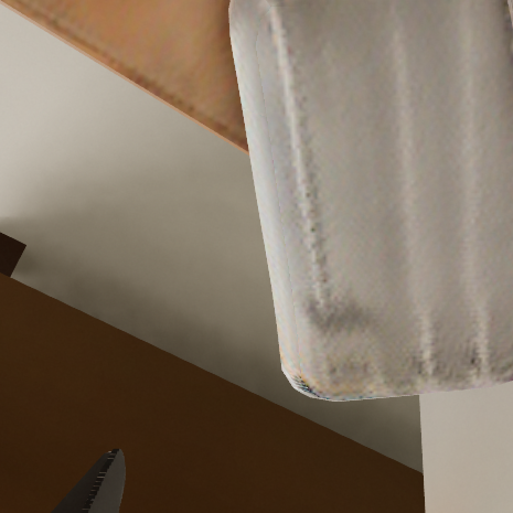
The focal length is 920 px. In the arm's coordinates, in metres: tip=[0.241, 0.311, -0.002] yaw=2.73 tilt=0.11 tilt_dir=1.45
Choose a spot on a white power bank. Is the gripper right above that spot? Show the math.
White power bank: pixel (415, 234)
Where the gripper would land: (381, 306)
Gap right in the picture ≈ 0.006 m
Gap up in the picture ≈ 0.018 m
Picture right, in the arm's axes = (cos(yaw), sin(yaw)) = (cos(2.73), sin(2.73)) = (-0.916, 0.400)
Picture up, in the arm's axes = (-sin(yaw), cos(yaw)) = (-0.400, -0.916)
Move = gap right × picture right + gap up × picture up = 0.006 × (-0.916, 0.400) + 0.018 × (-0.400, -0.916) = (-0.013, -0.014) m
Target = tip + move = (0.241, 0.311) + (-0.013, -0.014) = (0.228, 0.297) m
Length of the move = √((-0.013)² + (-0.014)²) = 0.019 m
Lined up (within 0.02 m)? 0.019 < 0.02, so yes
